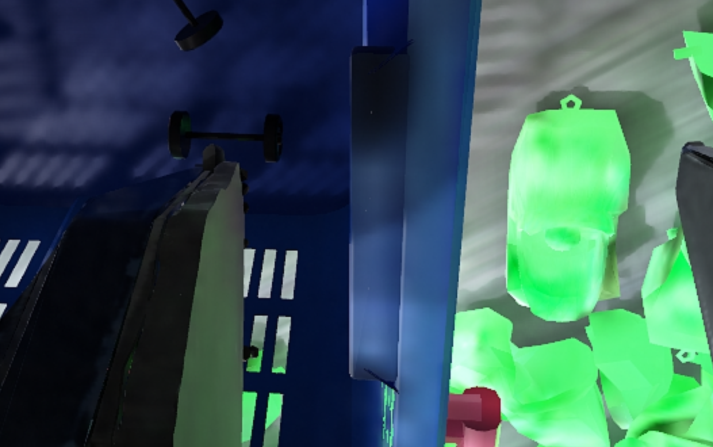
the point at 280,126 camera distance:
0.256 metres
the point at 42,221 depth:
0.277 metres
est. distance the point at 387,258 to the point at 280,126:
0.160 metres
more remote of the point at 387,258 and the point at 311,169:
the point at 311,169
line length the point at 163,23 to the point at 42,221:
0.071 metres
